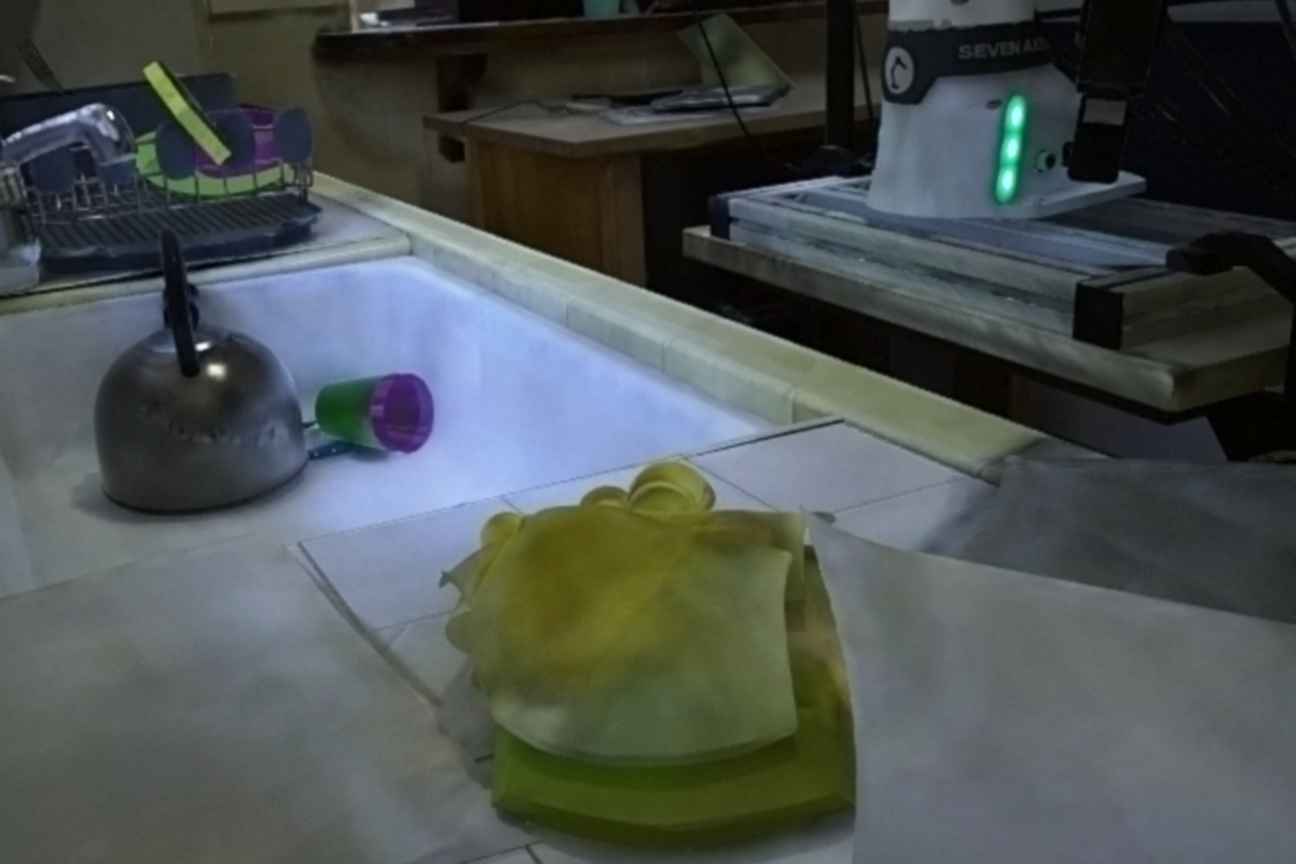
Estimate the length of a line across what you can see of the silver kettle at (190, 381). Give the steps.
True size ≈ 25.1 cm
Edge pixels: (166, 227), (211, 513)
Size in the image = √((211 - 166)² + (513 - 227)²) = 290 px
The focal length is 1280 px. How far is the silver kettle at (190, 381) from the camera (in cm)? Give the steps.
Depth = focal length · true size / size in the image = 1280 · 25.1 / 290 = 110.8 cm
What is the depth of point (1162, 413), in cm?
85.2
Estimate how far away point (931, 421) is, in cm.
72.1
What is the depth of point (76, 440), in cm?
126.4
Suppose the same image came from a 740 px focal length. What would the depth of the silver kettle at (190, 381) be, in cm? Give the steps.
Depth = focal length · true size / size in the image = 740 · 25.1 / 290 = 64.0 cm
